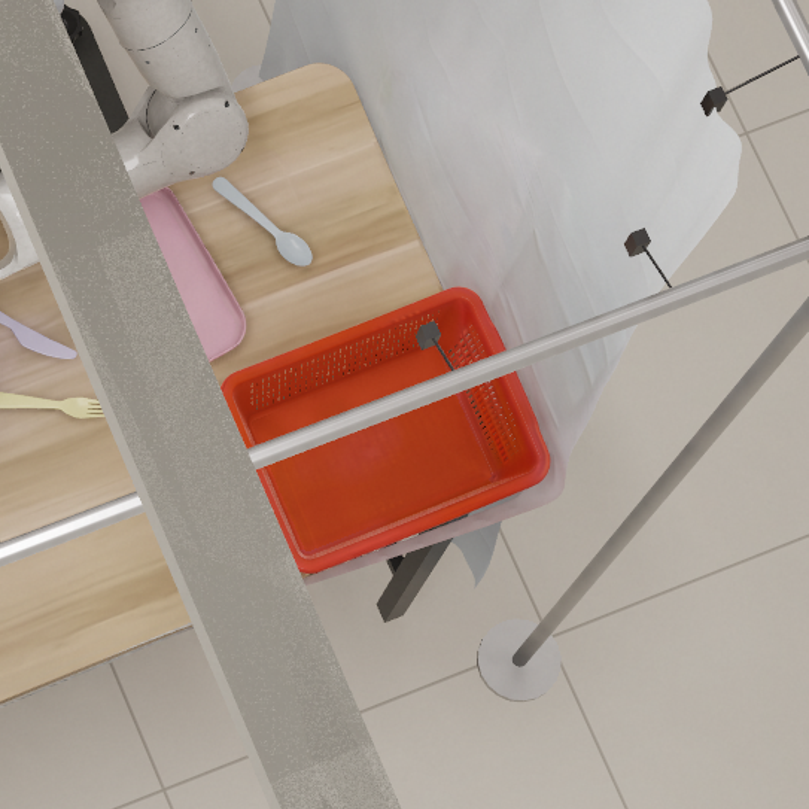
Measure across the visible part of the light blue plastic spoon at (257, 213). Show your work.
Actual size ~ 15.5 cm
Endpoints: (220, 177), (308, 263)
Apparent size = sqrt((308 - 220)**2 + (263 - 177)**2) = 123 px
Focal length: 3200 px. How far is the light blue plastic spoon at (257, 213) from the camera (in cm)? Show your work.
Distance = focal length * actual size / apparent size = 3200 * 15.5 / 123 = 403.3 cm
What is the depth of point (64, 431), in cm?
385.6
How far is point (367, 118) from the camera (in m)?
3.98
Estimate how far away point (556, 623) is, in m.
4.31
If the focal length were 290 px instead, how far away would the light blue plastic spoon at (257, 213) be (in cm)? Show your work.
Distance = focal length * actual size / apparent size = 290 * 15.5 / 123 = 36.5 cm
